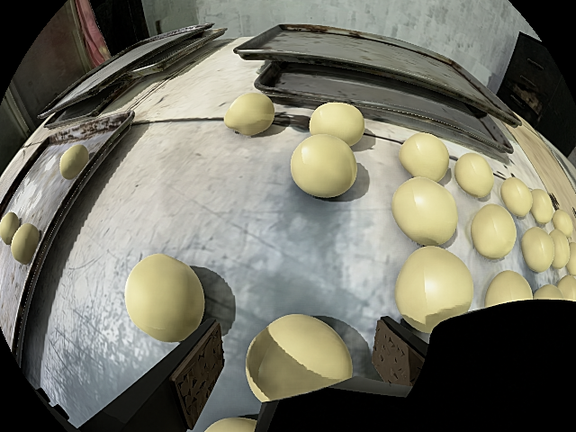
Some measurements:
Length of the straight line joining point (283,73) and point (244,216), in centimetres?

Around 30.8 cm.

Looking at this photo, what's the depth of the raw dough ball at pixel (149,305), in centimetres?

About 9.2 cm from the camera.

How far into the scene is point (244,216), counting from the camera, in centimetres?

Somewhere near 17.0 cm.

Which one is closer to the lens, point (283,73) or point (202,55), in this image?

Going with point (283,73).

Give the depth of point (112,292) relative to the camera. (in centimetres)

Maybe 12.9 cm.

